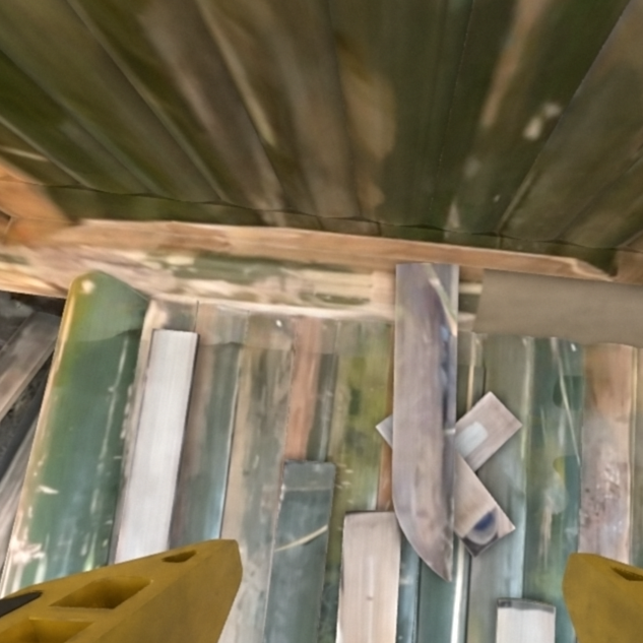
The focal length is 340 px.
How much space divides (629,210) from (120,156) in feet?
1.124

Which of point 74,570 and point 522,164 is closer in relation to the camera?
point 522,164

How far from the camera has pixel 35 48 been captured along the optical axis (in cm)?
22.0

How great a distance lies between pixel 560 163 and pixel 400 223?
0.118 metres

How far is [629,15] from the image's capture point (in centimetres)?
12.8

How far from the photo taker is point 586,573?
54mm

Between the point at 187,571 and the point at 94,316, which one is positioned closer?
the point at 187,571

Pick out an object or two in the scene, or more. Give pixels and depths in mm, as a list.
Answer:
- pointed bamboo slat (437,411): 268 mm
- bamboo scrap (288,569): 271 mm
- pale bamboo offcut (529,626): 213 mm
- long pale strip (165,352): 354 mm

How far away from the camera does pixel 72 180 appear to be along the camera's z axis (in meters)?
0.342

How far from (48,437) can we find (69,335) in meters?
0.091

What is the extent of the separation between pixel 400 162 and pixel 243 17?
94mm

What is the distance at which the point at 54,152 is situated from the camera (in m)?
0.303

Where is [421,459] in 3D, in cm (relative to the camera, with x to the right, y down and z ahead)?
(9.0, 12.2, 26.2)

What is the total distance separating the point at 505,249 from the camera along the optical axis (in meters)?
0.272

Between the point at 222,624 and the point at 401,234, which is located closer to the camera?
the point at 222,624

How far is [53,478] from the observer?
12.75 inches

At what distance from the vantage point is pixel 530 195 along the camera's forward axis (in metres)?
0.220

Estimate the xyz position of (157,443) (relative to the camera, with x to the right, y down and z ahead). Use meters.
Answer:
(-0.138, 0.118, 0.329)
